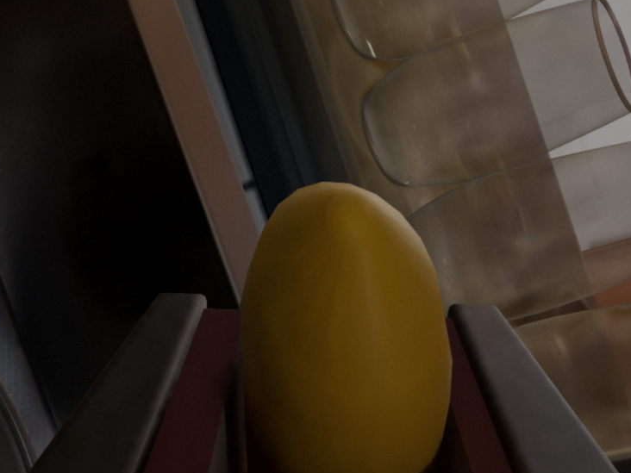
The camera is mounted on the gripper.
Input: What's the range from the camera to point 11,426 in cm? Roughly is fine. Reply in plain English.
Output: The camera depth at point 11,426 is 42 cm.
Input: Depth of point 231,253 from the viewer in cm? Roughly is fine. Reply in plain English.
Output: Measured from the camera, point 231,253 is 53 cm away.
Input: From the camera's point of view, which is nearer: point 269,102 or point 176,116? Reply in plain English.
Output: Looking at point 269,102 and point 176,116, what sits nearer the lens is point 176,116.
Input: Quick one: depth of point 456,375 in cm? Roughly is fine. Reply in plain English.
Output: Point 456,375 is at a depth of 6 cm.
